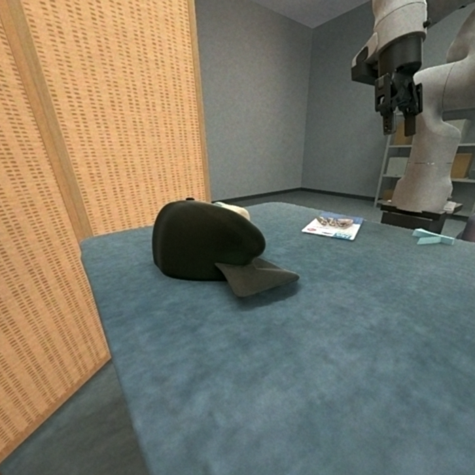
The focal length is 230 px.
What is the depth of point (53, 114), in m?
0.718
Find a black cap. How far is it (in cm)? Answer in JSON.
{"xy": [214, 250], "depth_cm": 35.3}
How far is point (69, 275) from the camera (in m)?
0.834
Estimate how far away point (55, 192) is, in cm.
76.1
